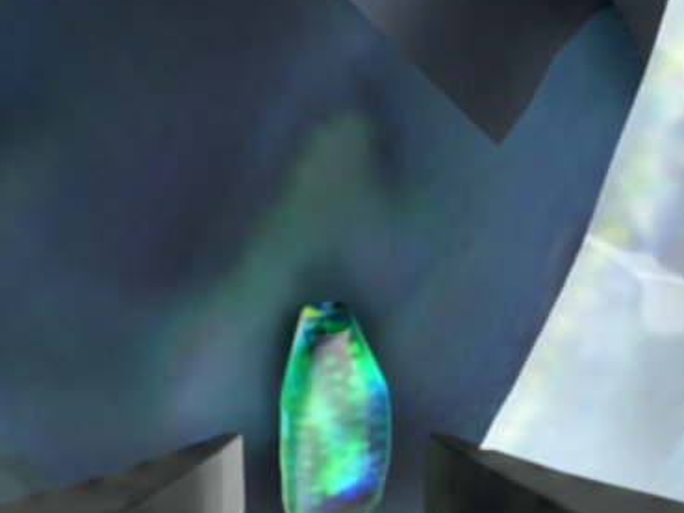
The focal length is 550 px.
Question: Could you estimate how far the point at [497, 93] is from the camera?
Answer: ~76 mm

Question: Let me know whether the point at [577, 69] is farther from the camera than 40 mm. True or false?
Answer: True

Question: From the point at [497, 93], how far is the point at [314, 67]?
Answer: ~25 mm

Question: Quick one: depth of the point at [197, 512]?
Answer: ~57 mm

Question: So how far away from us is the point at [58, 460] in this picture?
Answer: ~101 mm

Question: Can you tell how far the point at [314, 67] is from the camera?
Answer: ~70 mm

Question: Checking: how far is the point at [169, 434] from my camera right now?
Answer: ~102 mm

